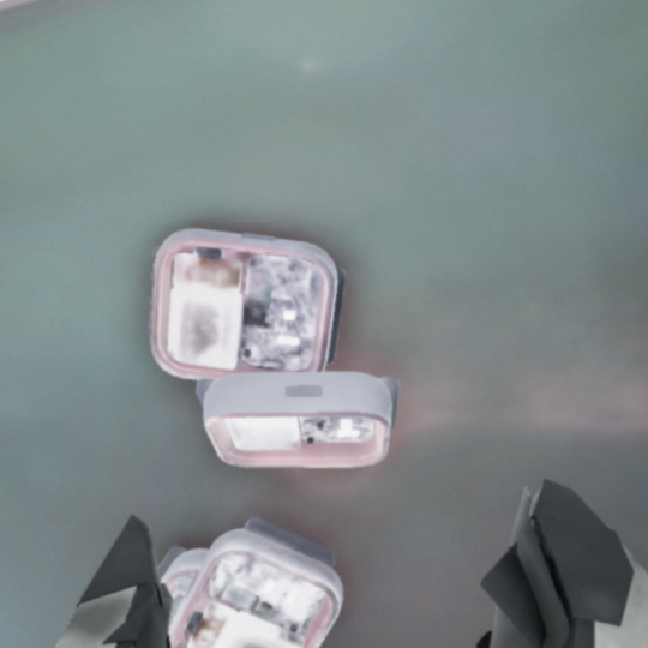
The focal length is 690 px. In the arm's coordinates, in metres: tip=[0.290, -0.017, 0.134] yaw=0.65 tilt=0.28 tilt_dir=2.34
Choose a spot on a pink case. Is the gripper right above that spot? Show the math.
Pink case: at (336, 427)
Spot straight below the gripper: (330, 435)
Gap right in the picture ~ 0.002 m
Gap up in the picture ~ 0.004 m
Picture right, in the arm's axes = (cos(yaw), sin(yaw)) = (cos(0.65), sin(0.65)) = (0.796, 0.605)
Picture up, in the arm's axes = (-sin(yaw), cos(yaw)) = (-0.605, 0.796)
Move = gap right * picture right + gap up * picture up = 0.002 * (0.796, 0.605) + 0.004 * (-0.605, 0.796) = (-0.001, 0.004) m
New position = tip + move = (0.290, -0.017) + (-0.001, 0.004) = (0.289, -0.013) m
Length of the move = sqrt((-0.001)**2 + 0.004**2) = 0.004 m
Lined up (within 0.02 m)? 0.004 < 0.02, so yes
